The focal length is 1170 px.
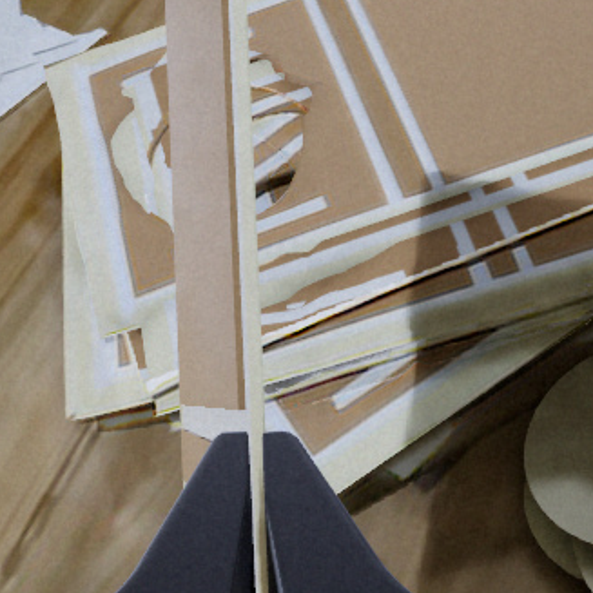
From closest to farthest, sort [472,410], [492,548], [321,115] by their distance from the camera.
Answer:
[492,548] → [472,410] → [321,115]

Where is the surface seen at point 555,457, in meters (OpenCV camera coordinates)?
(0.091, 0.057, 0.422)

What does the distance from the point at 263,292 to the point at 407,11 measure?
0.487ft

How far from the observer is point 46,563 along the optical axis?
1.347 ft

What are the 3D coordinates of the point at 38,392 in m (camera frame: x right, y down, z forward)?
(-0.101, 0.038, 0.455)

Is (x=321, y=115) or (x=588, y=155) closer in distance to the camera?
(x=588, y=155)

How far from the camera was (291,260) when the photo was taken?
0.440m

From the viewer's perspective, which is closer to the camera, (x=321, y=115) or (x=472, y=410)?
(x=472, y=410)

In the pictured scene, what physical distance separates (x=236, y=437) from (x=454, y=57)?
392mm

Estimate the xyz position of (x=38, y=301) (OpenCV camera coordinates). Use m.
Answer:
(-0.107, 0.002, 0.483)

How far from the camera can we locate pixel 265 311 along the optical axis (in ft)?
1.425

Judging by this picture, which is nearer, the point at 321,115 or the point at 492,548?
the point at 492,548

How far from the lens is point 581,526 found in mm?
404

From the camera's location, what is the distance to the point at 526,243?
0.426 metres

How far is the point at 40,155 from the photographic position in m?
0.536

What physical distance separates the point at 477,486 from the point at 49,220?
217 mm

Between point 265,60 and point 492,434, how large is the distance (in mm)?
188

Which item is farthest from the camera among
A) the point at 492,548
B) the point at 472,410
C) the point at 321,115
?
the point at 321,115

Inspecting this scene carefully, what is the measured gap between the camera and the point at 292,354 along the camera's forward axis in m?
0.420

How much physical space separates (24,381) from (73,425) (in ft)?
0.097

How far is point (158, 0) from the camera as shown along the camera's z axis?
0.606 meters

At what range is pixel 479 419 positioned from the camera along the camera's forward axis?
44.8cm

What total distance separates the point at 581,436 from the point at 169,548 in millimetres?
359
